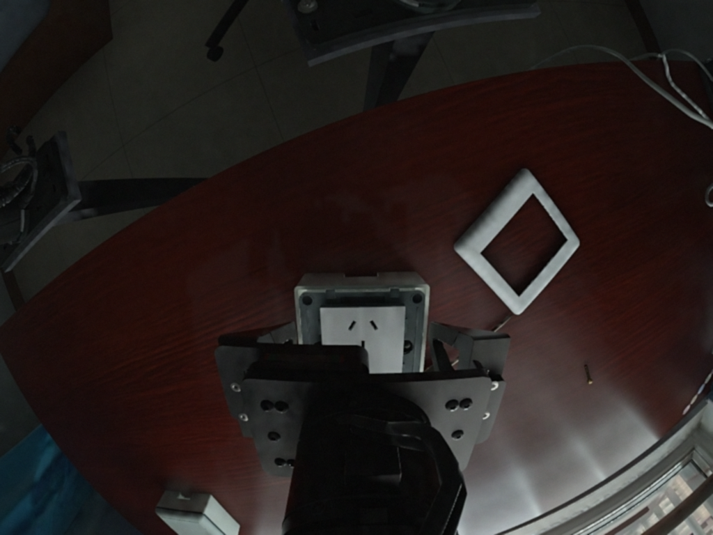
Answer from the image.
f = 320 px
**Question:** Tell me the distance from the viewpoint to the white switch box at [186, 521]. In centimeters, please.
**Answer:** Approximately 27.0 centimeters.

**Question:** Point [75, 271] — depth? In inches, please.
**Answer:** Depth: 9.1 inches.

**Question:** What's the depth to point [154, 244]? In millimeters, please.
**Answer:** 226 millimeters, roughly.

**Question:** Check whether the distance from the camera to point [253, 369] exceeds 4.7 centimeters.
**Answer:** Yes

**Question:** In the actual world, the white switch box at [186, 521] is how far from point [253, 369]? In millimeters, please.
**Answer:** Best guess: 368 millimeters.

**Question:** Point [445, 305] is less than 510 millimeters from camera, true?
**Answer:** Yes

